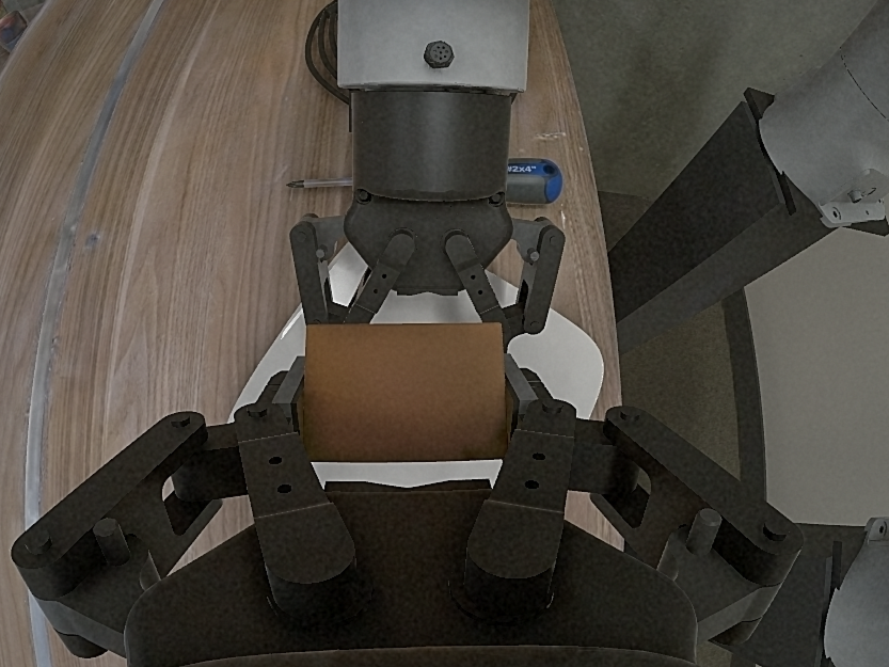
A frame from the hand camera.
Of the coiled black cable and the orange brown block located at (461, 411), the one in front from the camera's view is the orange brown block.
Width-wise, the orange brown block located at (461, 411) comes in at 37 mm.
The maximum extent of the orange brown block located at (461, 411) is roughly 54 mm.
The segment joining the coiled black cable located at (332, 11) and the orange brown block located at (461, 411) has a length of 453 mm.
